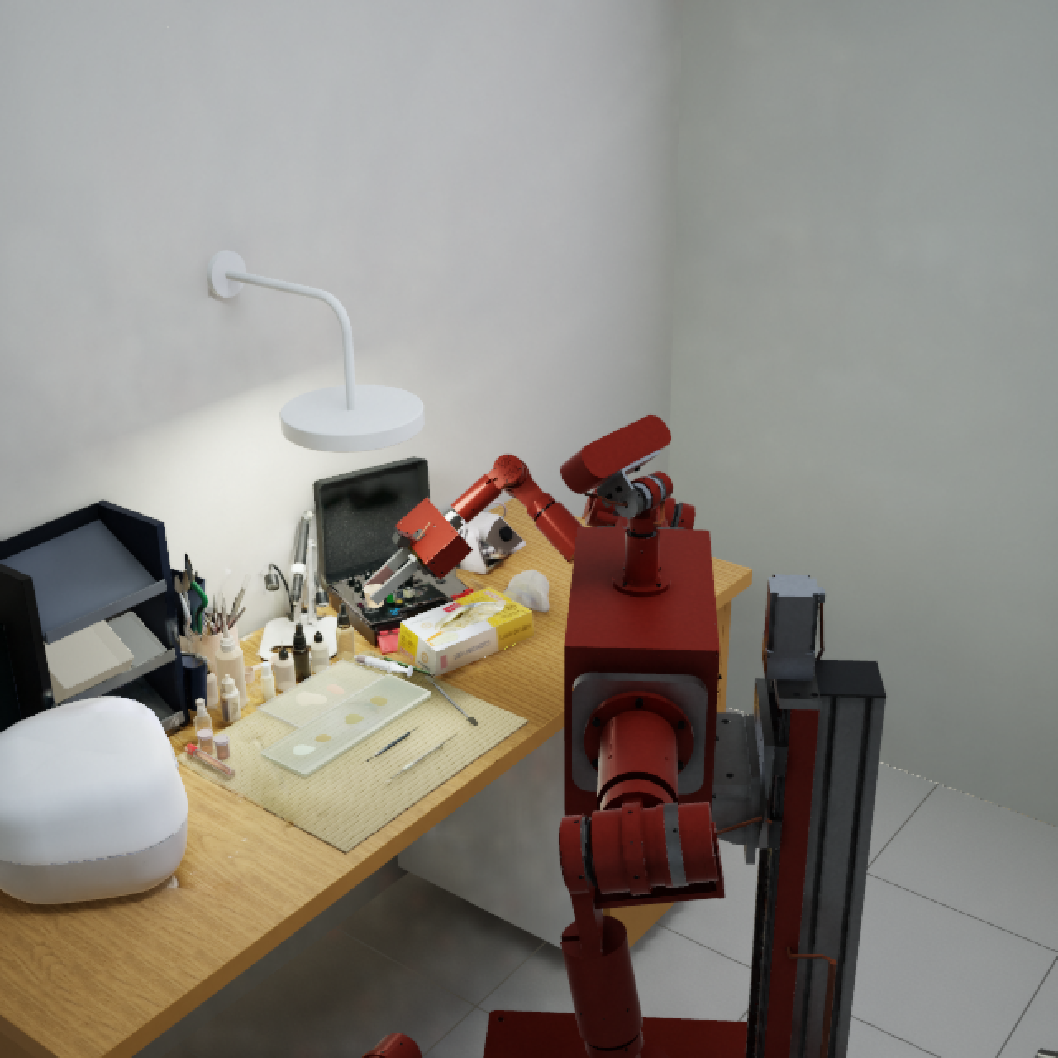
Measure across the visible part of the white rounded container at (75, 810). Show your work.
True span ≈ 28.5 cm
Edge pixels: (94, 698), (94, 899)
Apparent span = 899 - 698 = 201 px
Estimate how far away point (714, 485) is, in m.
3.448
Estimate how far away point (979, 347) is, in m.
2.923
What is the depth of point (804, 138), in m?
2.995
